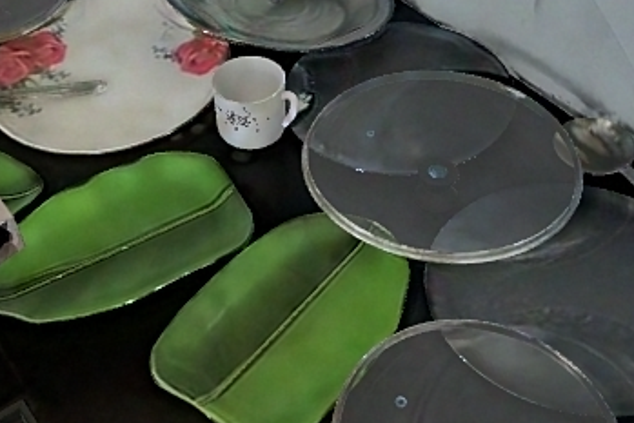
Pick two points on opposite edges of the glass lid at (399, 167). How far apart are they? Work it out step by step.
Real size ~ 23.1 cm
Edge pixels: (301, 167), (580, 167)
Size in the image = 580 - 301 = 279 px
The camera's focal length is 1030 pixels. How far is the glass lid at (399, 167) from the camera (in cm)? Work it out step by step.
Distance from the camera = focal length * real size / size in the image = 1030 * 23.1 / 279 = 85.3 cm
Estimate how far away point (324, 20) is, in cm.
110.8
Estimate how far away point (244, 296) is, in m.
0.844
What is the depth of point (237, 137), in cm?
96.2
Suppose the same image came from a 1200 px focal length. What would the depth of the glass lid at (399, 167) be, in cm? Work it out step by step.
Distance from the camera = focal length * real size / size in the image = 1200 * 23.1 / 279 = 99.4 cm
